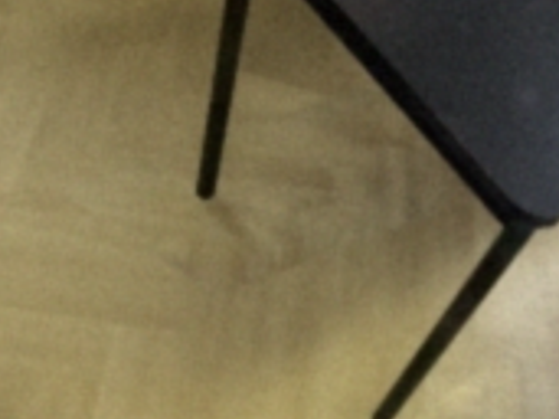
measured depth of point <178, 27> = 6.9 feet
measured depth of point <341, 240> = 6.0 feet
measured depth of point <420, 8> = 3.9 feet
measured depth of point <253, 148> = 6.3 feet
